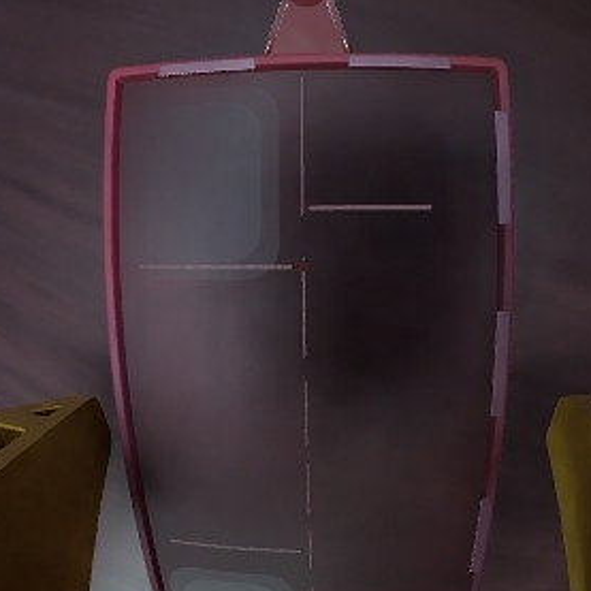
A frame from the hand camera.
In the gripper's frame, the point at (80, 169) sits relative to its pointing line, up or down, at 3.9 cm up.
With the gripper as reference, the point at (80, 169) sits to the left.
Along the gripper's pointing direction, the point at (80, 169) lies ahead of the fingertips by 5.4 cm.
